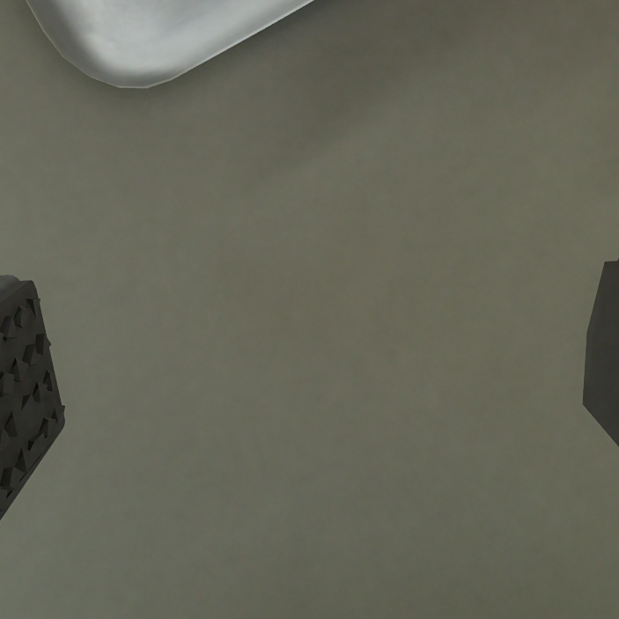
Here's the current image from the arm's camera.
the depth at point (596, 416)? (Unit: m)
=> approximately 0.090 meters
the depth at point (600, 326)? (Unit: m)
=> approximately 0.088 meters
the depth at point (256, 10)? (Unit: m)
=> approximately 0.129 meters
